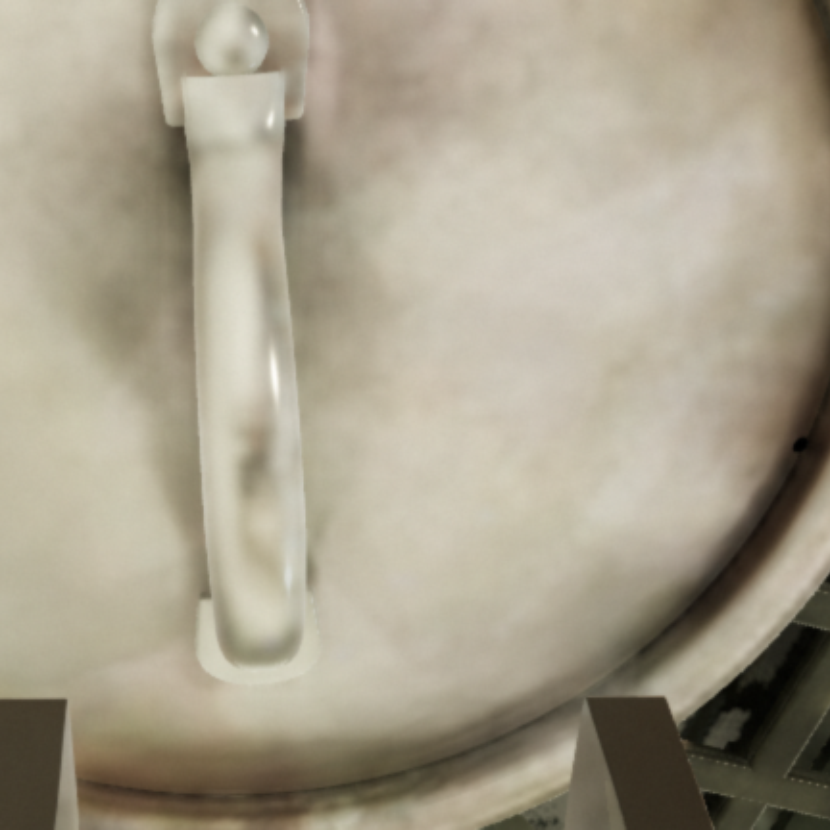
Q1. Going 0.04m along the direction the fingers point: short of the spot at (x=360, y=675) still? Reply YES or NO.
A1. YES

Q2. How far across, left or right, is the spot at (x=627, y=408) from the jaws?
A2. I'd say 0.049m to the right.

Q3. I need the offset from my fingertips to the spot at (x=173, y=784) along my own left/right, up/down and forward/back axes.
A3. Move the gripper 0.016m to the left, 0.091m down and 0.093m forward.

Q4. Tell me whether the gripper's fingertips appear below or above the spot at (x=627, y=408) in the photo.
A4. The gripper's fingertips appear below the spot at (x=627, y=408) in the photo.

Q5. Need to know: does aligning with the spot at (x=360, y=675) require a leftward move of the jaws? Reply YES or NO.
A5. NO

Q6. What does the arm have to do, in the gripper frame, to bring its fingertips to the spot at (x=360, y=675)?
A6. The TCP reaches the spot at (x=360, y=675) after a tool-frame translation of 0.013m to the right, 0.061m down and 0.086m forward.

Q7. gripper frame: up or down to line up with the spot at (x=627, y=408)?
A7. In gripper coordinates, pointing straight at the spot at (x=627, y=408) requires the gripper to move down.

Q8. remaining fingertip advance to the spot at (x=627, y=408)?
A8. Estimated 0.088m.

